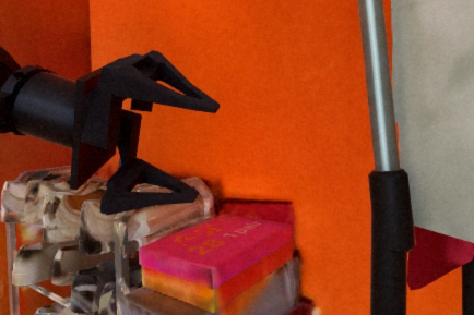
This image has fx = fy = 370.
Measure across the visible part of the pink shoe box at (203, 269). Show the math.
Actual size: about 26.5 cm
Opposite edges: (153, 289), (292, 235)
Apparent size = sqrt((292 - 153)^2 + (289 - 235)^2) = 149 px
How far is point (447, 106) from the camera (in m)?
0.209
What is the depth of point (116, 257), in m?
0.632
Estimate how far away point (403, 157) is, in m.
0.239
